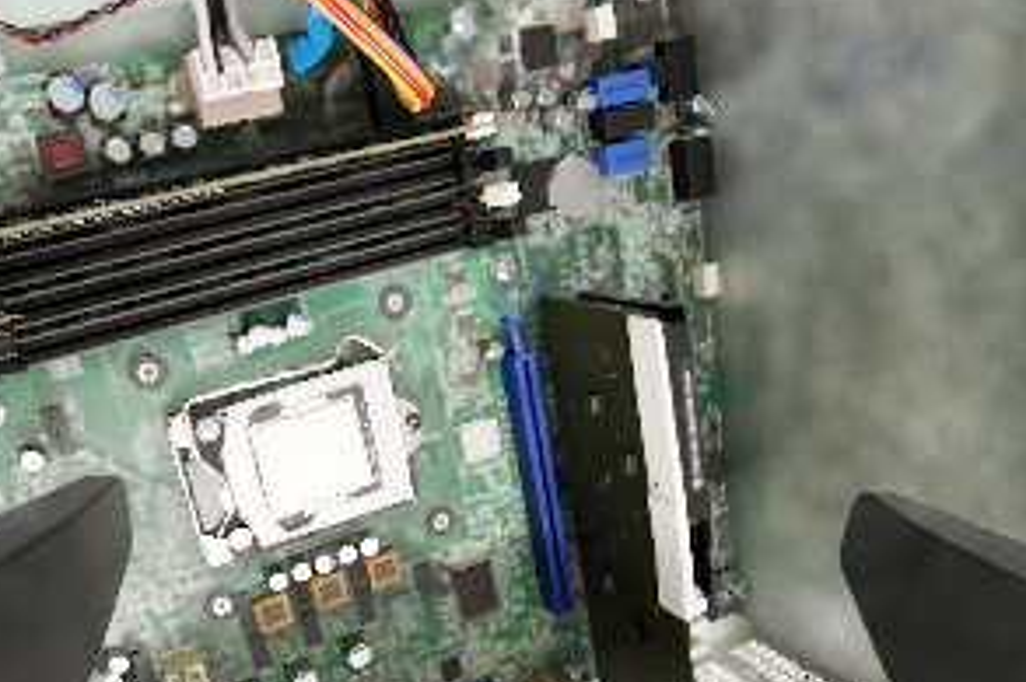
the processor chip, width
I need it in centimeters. 3.7 centimetres
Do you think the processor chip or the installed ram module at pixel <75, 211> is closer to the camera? The installed ram module
